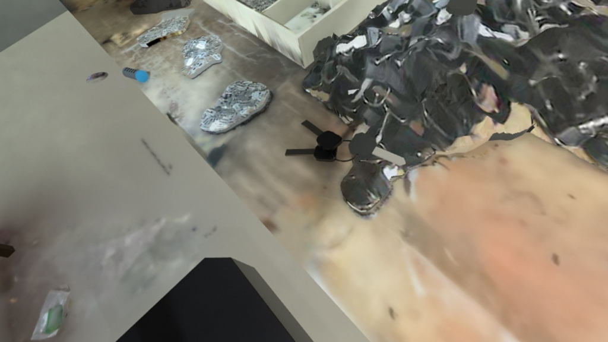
**Question:** Which lies at a shorter distance from the camera: the point at (348, 22) or the point at (471, 82)? Reply in plain English.
**Answer:** Comparing the point at (348, 22) and the point at (471, 82), the smaller distance from the camera belongs to the point at (471, 82).

**Question:** Which of the point at (439, 73) and the point at (315, 43) is at the front, depth-wise? Reply in plain English.
**Answer:** In the comparison between the point at (439, 73) and the point at (315, 43), the closer to the camera is the point at (439, 73).

**Question:** Is the point at (225, 290) nearer the camera than the point at (388, 101) is? True or false?
**Answer:** False.

**Question:** How much distance separates the camera from the point at (282, 36)? In inches, please. Reply in plain English.
**Answer:** Measured from the camera, the point at (282, 36) is 10.9 inches away.

**Question:** How far is it from the point at (282, 36) over to the point at (471, 82)? In inches, please. Reply in plain English.
**Answer:** The point at (471, 82) lies at a distance from the point at (282, 36) of about 7.1 inches.

